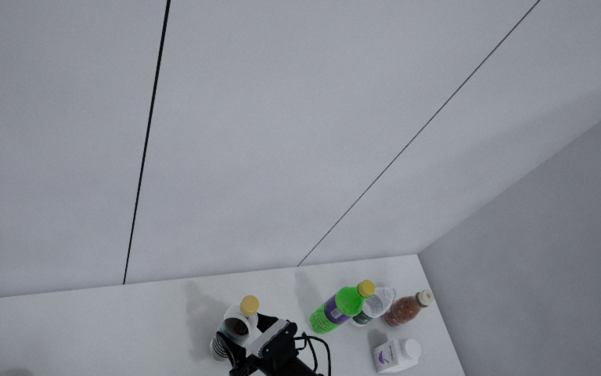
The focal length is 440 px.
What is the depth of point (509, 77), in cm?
62.9
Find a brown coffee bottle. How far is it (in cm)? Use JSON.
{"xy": [407, 306], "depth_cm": 103.5}
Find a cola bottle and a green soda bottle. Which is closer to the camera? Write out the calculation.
Cola bottle: at (237, 326), depth ~ 75.9 cm
Green soda bottle: at (340, 309), depth ~ 90.0 cm
Comparison: 75.9 < 90.0
Answer: cola bottle
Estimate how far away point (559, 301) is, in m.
0.89
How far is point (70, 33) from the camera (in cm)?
39.8
